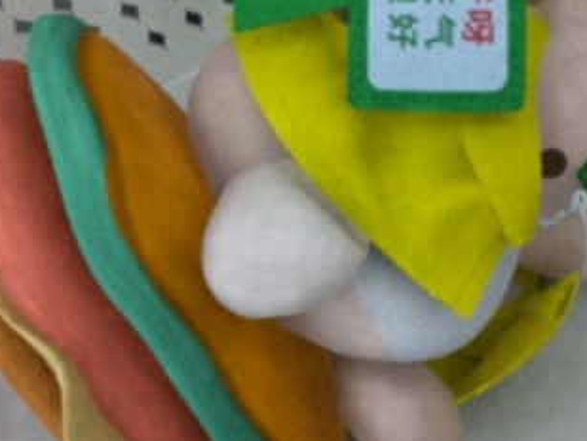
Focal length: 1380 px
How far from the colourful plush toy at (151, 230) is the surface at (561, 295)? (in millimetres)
About 99 mm.
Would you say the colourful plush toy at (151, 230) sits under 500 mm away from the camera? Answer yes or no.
Yes.
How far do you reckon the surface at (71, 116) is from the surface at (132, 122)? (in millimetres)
About 15 mm.
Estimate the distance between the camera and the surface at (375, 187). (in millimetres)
About 274 mm.
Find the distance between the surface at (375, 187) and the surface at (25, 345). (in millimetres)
About 76 mm.
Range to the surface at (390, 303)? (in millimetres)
About 287 mm.
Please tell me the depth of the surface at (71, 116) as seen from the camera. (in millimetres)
About 259 mm.
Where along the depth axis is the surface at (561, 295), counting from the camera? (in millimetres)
About 309 mm.
